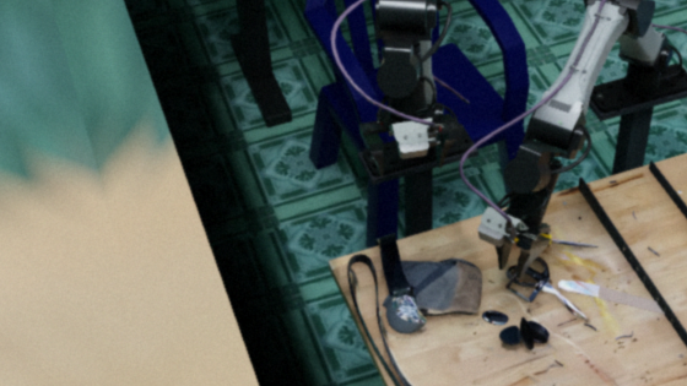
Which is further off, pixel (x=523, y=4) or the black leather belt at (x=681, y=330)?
Pixel (x=523, y=4) is the more distant one.

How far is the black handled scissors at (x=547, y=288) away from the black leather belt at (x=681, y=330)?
Best guess: 0.22 m.

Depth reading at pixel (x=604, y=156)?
The camera is 3.00 m from pixel (x=604, y=156).

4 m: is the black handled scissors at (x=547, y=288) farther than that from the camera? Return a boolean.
False

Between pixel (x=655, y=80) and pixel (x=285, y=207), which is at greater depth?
Farther: pixel (x=285, y=207)

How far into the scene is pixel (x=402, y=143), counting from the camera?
Maybe 1.68 m.

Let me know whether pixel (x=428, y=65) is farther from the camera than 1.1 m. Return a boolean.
True

